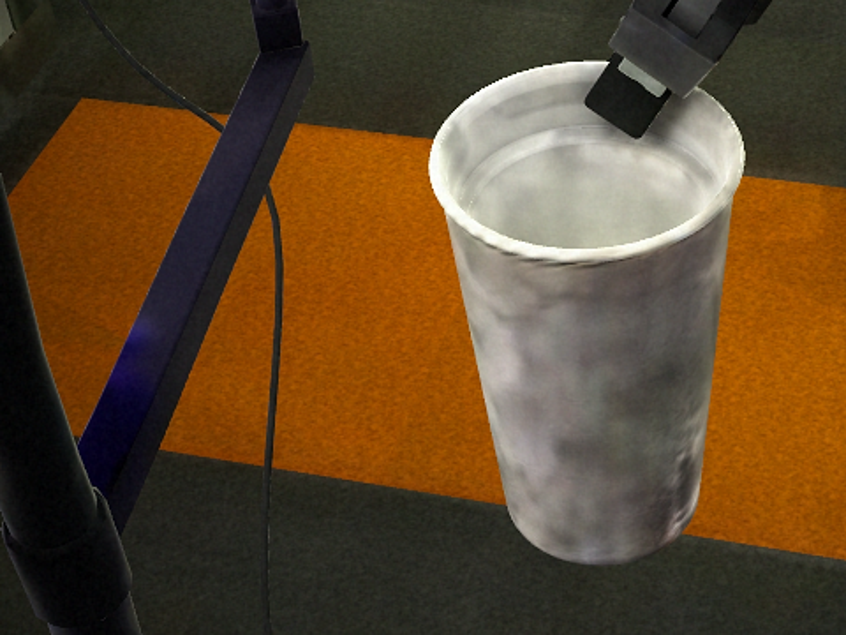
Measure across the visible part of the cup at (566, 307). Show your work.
True size ~ 16.0 cm
Endpoints: (534, 546), (600, 62)
Apparent size = sqrt((600 - 534)**2 + (546 - 62)**2) = 488 px
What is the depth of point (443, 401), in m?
2.199
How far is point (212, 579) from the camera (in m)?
2.031
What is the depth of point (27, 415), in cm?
62.3
